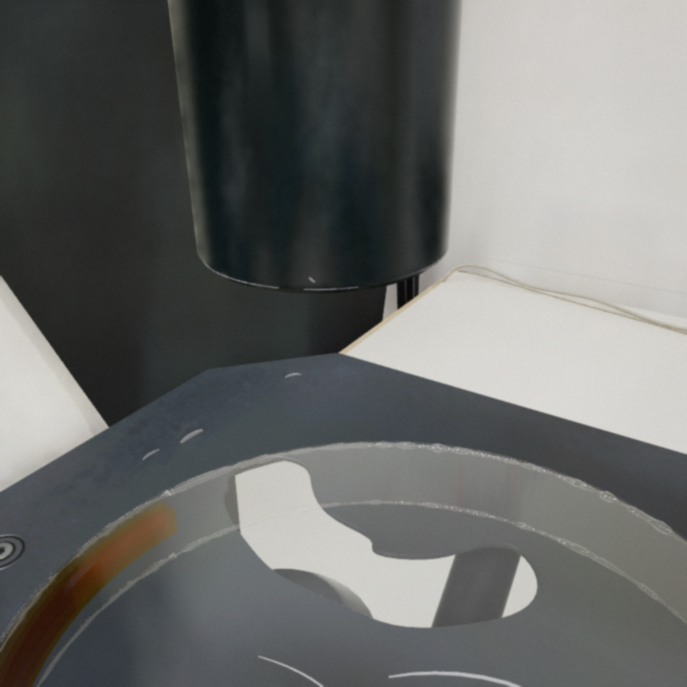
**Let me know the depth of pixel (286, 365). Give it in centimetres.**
25.0 cm

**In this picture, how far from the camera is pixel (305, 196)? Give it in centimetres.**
10.5 cm

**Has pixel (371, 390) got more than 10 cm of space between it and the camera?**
yes

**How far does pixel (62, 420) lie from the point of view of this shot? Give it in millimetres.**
229 mm

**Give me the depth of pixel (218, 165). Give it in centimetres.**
10.9 cm

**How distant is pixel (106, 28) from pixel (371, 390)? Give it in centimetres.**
37.6 cm

